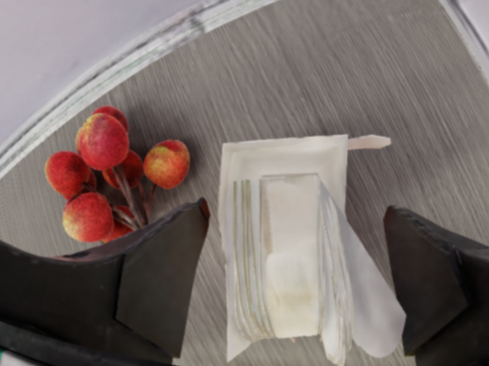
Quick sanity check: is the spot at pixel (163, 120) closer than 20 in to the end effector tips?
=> Yes
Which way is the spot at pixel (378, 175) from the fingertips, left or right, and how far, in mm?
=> 69 mm right
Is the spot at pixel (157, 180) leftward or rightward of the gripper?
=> Left
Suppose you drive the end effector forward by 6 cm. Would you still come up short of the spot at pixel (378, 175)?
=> Yes
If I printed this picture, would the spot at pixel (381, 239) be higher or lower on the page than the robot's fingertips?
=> Lower
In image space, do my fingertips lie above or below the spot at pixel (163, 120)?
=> Below
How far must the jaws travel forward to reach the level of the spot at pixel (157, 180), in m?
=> 0.067 m
